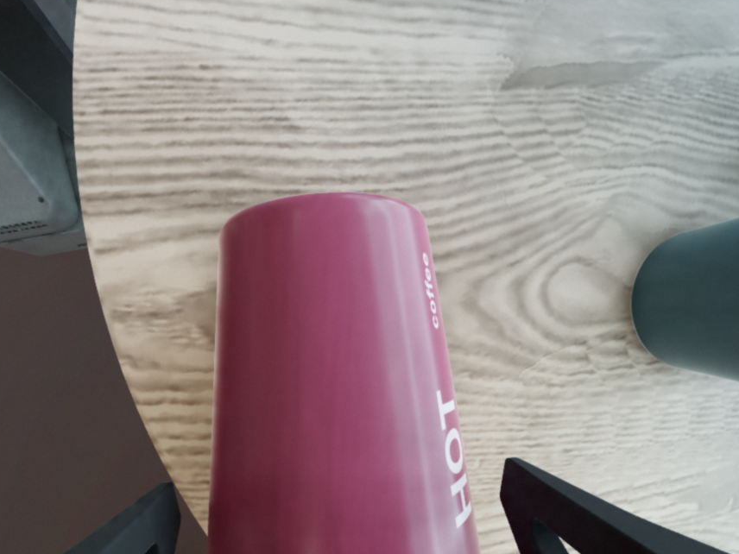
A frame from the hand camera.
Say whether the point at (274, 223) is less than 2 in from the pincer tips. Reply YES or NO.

NO.

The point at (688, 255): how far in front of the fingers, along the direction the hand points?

About 3 in.

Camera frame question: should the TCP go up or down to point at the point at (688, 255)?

Up.

